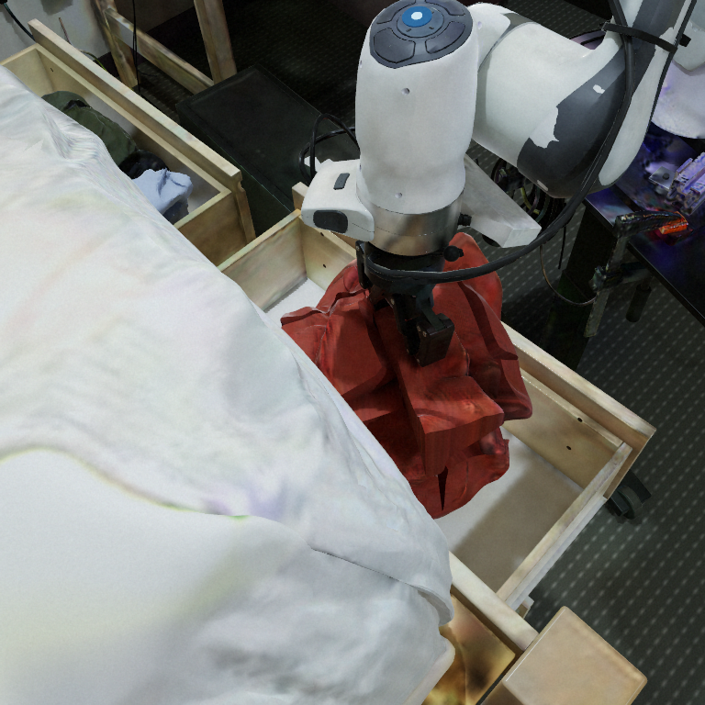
**Question:** What's the 3D distance the point at (285, 210) to the point at (318, 526) (meters)? A rough figure will do. Format: JSON
**Answer:** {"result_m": 1.17}

**Question:** What is the depth value of the point at (285, 210) (meters)? A rough figure will do. Format: JSON
**Answer:** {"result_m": 1.44}

**Question:** Tell me the distance from the viewpoint to the point at (665, 341). Use meters. A rough figure will do. Format: JSON
**Answer:** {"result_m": 1.75}

**Question:** Under 0.16 m from the camera, the point at (318, 526)? Format: JSON
**Answer:** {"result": false}

**Question:** Length of the straight line joining the point at (639, 314) and the point at (665, 341) (meters)? A rough figure will do. Format: JSON
**Answer:** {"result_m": 0.74}

**Question:** Checking: how far is the point at (692, 28) from my camera right now (meters)? A rough figure will do. Format: JSON
**Answer:** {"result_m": 0.89}

**Question:** Has the point at (681, 283) got more than 0.6 m of space between it and the camera? Format: JSON
**Answer:** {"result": true}

**Question:** depth from camera for the point at (664, 490)
Use meters. A rough figure will do. Format: JSON
**Answer:** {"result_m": 1.54}

